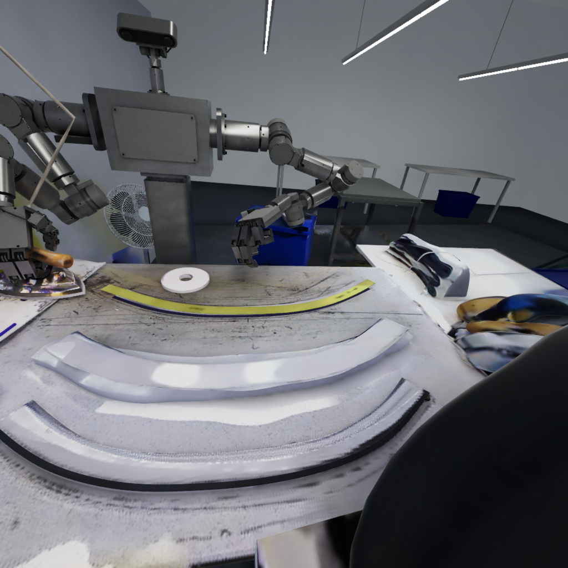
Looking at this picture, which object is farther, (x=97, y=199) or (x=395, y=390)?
(x=97, y=199)

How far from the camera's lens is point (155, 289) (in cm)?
84.0

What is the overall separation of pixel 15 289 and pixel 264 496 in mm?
808

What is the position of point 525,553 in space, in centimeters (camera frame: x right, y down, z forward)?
(18.8, 21.0, 21.4)

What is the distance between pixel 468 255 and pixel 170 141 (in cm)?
146.6

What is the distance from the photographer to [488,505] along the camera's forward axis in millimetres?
240

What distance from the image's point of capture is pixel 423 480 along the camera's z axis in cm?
26.4

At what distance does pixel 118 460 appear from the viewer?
424 mm

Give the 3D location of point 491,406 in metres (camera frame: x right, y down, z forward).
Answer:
(0.248, 0.146, 0.327)

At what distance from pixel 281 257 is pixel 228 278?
916 millimetres

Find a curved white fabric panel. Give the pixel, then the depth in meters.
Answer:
(109, 368), 0.522 meters

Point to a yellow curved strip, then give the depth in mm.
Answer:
(180, 306), 776 mm

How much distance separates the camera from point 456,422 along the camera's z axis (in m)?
0.314

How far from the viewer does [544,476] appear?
256 mm

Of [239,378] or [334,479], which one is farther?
[239,378]

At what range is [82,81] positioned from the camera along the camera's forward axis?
1492 mm

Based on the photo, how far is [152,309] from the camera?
0.754 m

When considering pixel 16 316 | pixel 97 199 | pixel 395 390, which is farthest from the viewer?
pixel 97 199

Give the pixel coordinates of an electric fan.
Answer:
(131, 222)

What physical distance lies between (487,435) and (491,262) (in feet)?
4.570
